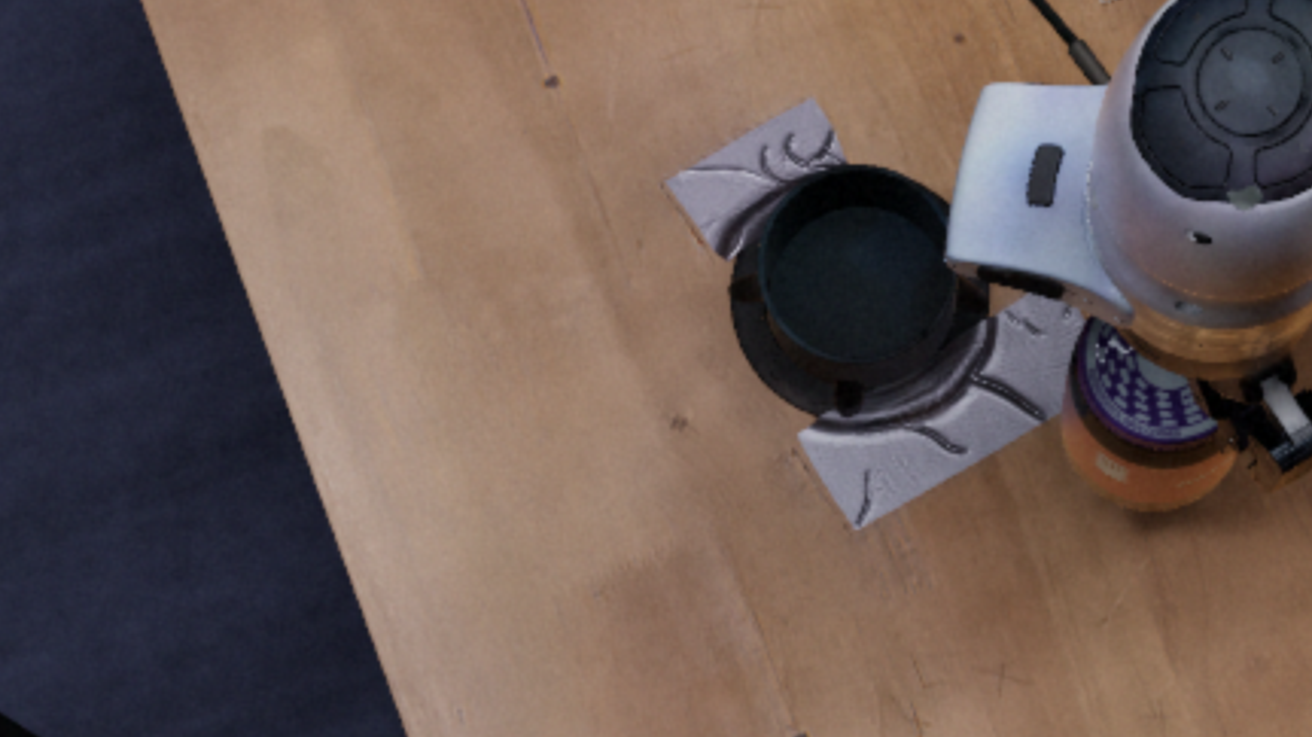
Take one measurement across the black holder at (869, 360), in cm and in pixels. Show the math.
Real span ≈ 16.5 cm
Edge pixels: (782, 115), (984, 456)
Span in pixels = √((984 - 782)² + (456 - 115)²) = 396 px
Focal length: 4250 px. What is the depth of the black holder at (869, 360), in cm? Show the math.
Depth = focal length · real span / span in pixels = 4250 · 16.5 / 396 = 177.1 cm
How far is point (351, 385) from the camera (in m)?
1.75
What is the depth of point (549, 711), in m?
1.72
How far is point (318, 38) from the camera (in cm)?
177.1
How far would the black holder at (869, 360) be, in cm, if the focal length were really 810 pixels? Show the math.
Depth = focal length · real span / span in pixels = 810 · 16.5 / 396 = 33.8 cm
